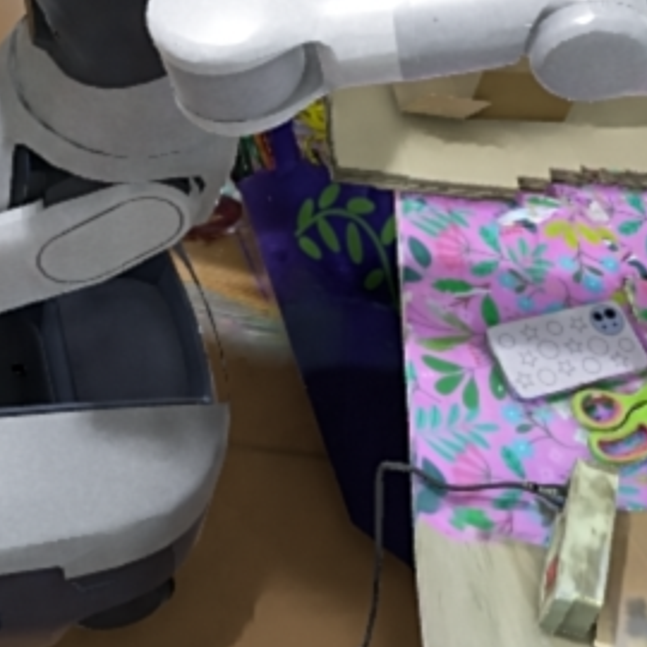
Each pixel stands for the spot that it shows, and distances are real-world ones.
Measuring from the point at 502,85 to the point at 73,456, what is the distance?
0.626m

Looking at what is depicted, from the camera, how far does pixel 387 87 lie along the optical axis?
6.207ft

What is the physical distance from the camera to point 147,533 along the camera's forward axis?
2.091m

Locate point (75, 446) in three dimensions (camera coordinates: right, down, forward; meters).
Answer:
(-0.269, 0.134, 2.068)

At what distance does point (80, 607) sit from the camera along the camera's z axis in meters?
2.147

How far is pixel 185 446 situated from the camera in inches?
83.83

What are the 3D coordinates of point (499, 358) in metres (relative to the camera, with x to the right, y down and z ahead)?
(0.163, 0.033, 1.723)

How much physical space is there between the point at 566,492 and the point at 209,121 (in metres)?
0.447

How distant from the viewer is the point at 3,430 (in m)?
2.051

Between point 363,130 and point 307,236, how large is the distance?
2.540 ft

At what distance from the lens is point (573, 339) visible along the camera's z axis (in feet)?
5.768

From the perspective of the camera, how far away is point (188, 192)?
1.930 meters

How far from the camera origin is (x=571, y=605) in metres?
1.532

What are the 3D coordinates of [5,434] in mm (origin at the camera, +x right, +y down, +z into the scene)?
(-340, 119, 2049)

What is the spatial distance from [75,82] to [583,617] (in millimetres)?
685

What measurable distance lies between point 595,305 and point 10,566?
2.279 ft

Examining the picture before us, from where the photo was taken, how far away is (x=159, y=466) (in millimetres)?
2099

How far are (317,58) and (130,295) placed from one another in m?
0.908
